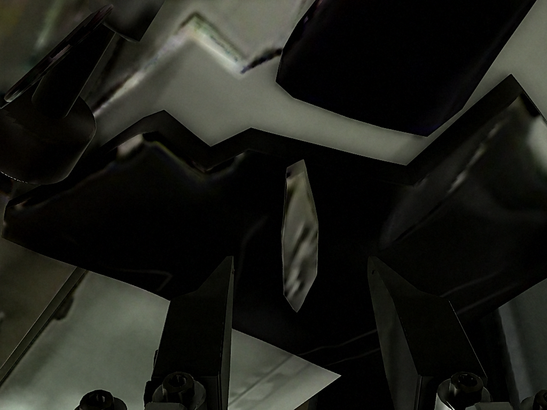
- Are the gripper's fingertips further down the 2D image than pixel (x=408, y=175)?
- Yes.
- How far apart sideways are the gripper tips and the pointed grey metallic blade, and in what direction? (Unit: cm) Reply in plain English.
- 0.2 centimeters to the left to line up with the pointed grey metallic blade.
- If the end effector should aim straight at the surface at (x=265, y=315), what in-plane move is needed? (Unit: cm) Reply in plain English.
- 1.1 centimeters to the left and 4.5 centimeters down in the gripper frame.
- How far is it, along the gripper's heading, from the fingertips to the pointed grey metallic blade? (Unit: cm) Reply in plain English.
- Roughly 1.6 centimeters.
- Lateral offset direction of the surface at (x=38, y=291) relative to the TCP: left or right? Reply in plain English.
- Left, no doubt.
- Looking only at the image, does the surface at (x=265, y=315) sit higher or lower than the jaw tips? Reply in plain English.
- In the image, the surface at (x=265, y=315) appears lower than the jaw tips.
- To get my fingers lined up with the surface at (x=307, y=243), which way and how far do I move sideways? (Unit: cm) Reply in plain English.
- It's 0.2 centimeters to the right.
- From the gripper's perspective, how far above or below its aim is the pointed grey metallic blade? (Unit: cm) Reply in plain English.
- Shift 0.3 centimeters up to line up.
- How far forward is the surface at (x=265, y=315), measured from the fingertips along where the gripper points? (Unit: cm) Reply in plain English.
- 4.0 centimeters.
